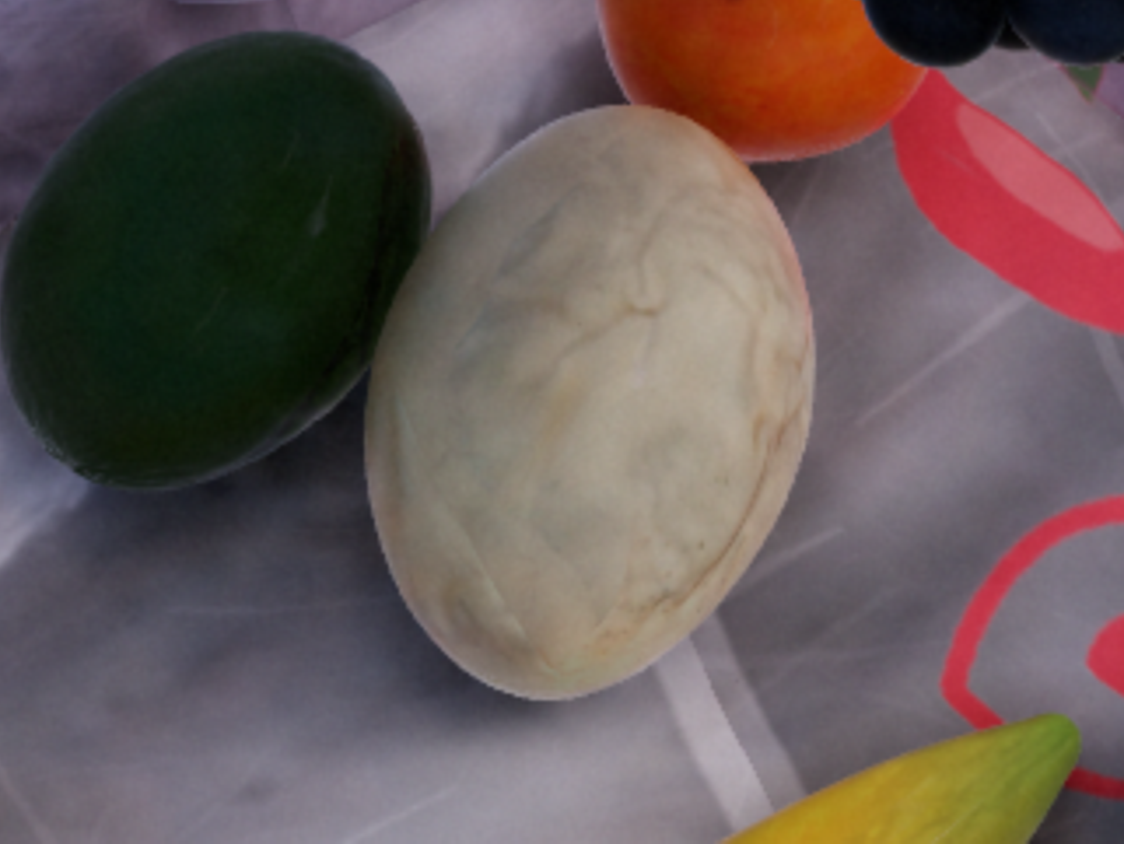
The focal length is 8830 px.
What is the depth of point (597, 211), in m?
1.288
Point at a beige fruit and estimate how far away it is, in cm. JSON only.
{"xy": [516, 485], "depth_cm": 127.5}
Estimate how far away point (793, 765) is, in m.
1.317
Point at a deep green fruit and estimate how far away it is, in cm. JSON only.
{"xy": [134, 330], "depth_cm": 128.5}
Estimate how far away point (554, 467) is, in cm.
127.5
